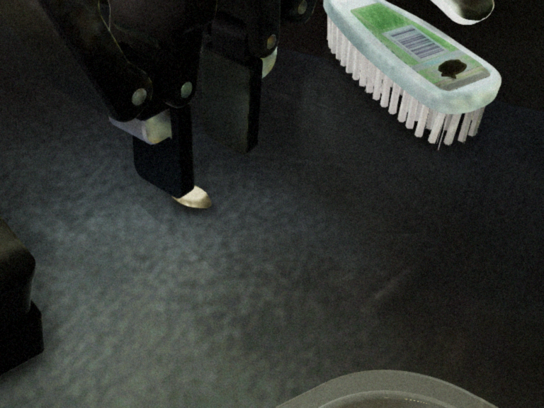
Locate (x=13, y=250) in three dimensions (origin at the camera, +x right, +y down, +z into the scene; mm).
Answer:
(-70, 13, 192)

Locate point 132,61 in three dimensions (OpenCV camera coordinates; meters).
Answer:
(-0.039, -0.040, 0.200)

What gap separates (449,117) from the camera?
31.3 centimetres

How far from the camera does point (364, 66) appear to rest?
33.3 centimetres

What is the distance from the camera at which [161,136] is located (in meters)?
0.217

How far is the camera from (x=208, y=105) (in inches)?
10.16

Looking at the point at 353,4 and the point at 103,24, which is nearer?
the point at 103,24

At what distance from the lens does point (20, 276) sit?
18.5 cm

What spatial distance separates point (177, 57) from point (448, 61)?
156 millimetres

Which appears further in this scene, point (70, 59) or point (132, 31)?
point (132, 31)

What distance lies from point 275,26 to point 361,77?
0.114 m

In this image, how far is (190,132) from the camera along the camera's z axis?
0.223 metres

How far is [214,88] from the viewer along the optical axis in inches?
9.90

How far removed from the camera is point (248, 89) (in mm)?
241

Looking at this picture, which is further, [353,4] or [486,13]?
[353,4]

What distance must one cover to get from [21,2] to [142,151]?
0.274 ft
